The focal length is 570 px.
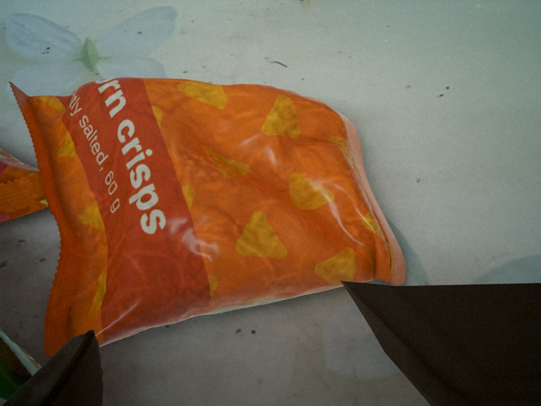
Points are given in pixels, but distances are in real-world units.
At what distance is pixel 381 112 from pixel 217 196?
13.6cm

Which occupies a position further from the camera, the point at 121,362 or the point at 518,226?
the point at 518,226

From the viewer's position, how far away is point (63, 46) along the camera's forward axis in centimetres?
33.4

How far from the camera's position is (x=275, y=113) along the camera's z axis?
0.752ft

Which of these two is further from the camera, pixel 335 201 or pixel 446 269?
pixel 446 269

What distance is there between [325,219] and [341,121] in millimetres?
48

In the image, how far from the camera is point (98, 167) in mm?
220

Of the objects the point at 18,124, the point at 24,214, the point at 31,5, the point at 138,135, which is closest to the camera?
the point at 138,135

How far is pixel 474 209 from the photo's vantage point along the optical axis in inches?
10.53

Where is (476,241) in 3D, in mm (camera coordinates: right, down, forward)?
(93, 17, 257)

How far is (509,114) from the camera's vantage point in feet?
1.007

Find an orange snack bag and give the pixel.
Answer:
(245, 175)

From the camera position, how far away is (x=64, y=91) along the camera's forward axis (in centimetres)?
31.1

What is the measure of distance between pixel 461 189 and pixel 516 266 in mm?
45

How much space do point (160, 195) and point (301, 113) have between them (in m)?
0.072

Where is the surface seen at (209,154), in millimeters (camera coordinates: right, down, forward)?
(-23, -19, 218)

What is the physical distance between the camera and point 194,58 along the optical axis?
1.083 ft

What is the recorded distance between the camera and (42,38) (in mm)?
338
